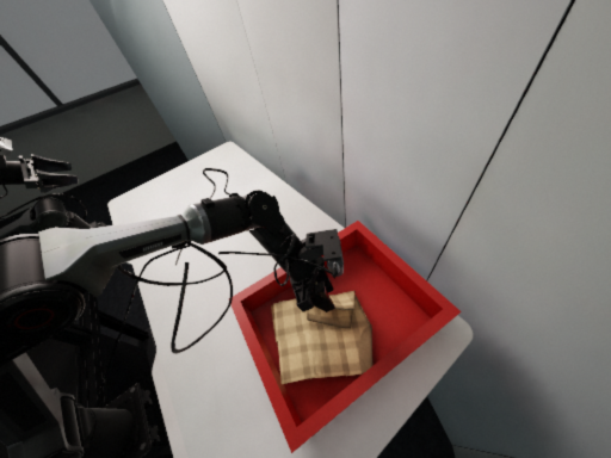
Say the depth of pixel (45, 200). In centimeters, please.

Approximately 67.8 centimeters.

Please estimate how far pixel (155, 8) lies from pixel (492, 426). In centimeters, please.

Approximately 175.9 centimeters.

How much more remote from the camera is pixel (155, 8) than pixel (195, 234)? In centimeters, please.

Approximately 61.1 centimeters.

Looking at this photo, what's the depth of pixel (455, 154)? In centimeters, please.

Approximately 43.2 centimeters.

